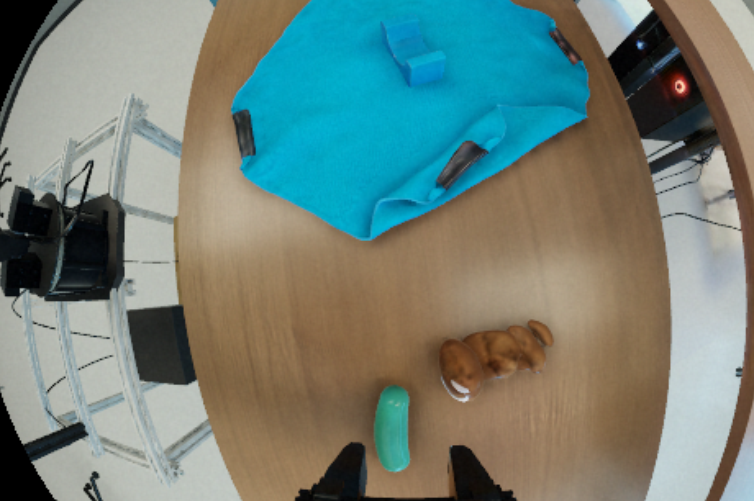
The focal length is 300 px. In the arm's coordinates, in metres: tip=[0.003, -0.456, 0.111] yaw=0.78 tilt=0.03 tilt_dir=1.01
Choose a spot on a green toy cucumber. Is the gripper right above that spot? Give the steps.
Green toy cucumber: at (397, 444)
Where the gripper would land: (406, 427)
Error right in the picture ≈ -0.006 m
Error up in the picture ≈ -0.011 m
Picture right, in the arm's axes = (cos(yaw), sin(yaw)) = (cos(0.78), sin(0.78)) = (0.711, 0.703)
Picture up, in the arm's axes = (-sin(yaw), cos(yaw)) = (-0.703, 0.711)
Move = error right · picture right + error up · picture up = -0.006 · (0.711, 0.703) + (-0.011) · (-0.703, 0.711) = (0.003, -0.012) m
New position = tip + move = (0.003, -0.456) + (0.003, -0.012) = (0.006, -0.468) m
Length of the move = √(0.003² + (-0.012)²) = 0.012 m
Lined up (within 0.02 m)? 0.012 < 0.02, so yes
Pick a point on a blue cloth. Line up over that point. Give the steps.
Blue cloth: at (377, 148)
Where the gripper would land: (406, 427)
Error right in the picture ≈ -0.022 m
Error up in the picture ≈ 0.200 m
Picture right, in the arm's axes = (cos(yaw), sin(yaw)) = (cos(0.78), sin(0.78)) = (0.711, 0.703)
Picture up, in the arm's axes = (-sin(yaw), cos(yaw)) = (-0.703, 0.711)
Move = error right · picture right + error up · picture up = -0.022 · (0.711, 0.703) + 0.200 · (-0.703, 0.711) = (-0.156, 0.127) m
New position = tip + move = (0.003, -0.456) + (-0.156, 0.127) = (-0.153, -0.329) m
Length of the move = √((-0.156)² + 0.127²) = 0.201 m
Lined up before the move (within 0.02 m)? 0.201 ≥ 0.02, so no
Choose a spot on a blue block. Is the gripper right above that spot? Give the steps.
Blue block: at (408, 48)
Where the gripper would land: (406, 427)
Error right in the picture ≈ 0.001 m
Error up in the picture ≈ 0.293 m
Picture right, in the arm's axes = (cos(yaw), sin(yaw)) = (cos(0.78), sin(0.78)) = (0.711, 0.703)
Picture up, in the arm's axes = (-sin(yaw), cos(yaw)) = (-0.703, 0.711)
Move = error right · picture right + error up · picture up = 0.001 · (0.711, 0.703) + 0.293 · (-0.703, 0.711) = (-0.205, 0.209) m
New position = tip + move = (0.003, -0.456) + (-0.205, 0.209) = (-0.202, -0.247) m
Length of the move = √((-0.205)² + 0.209²) = 0.293 m
Lined up (within 0.02 m)? 0.293 ≥ 0.02, so no
